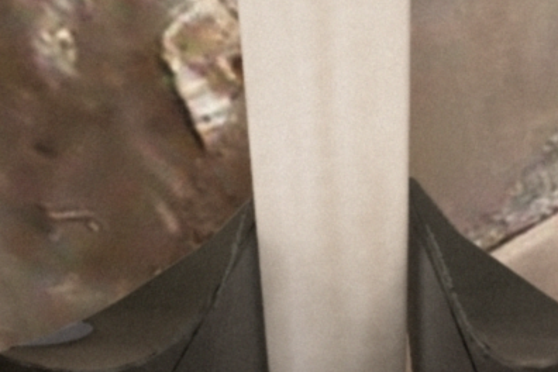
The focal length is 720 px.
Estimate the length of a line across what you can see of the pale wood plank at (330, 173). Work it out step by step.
Real span ≈ 2.4 cm
Opposite edges: (252, 173), (408, 173)
Apparent span = 408 - 252 = 156 px
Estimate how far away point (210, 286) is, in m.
0.092
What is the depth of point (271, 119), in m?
0.105
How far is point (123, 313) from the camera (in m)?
0.084
